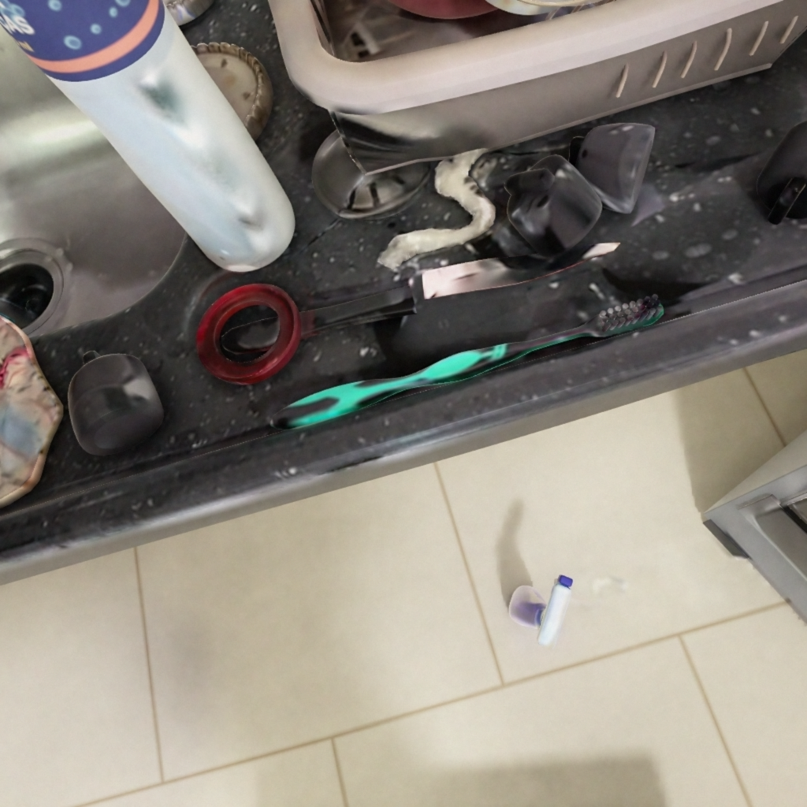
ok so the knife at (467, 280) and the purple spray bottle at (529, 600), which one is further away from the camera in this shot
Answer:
Probably the purple spray bottle.
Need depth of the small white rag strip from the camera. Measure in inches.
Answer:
Close to 12.9 inches.
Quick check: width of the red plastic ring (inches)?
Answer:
Around 2.3 inches, I'd say.
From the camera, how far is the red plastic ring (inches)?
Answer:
I'd say 12.4 inches.
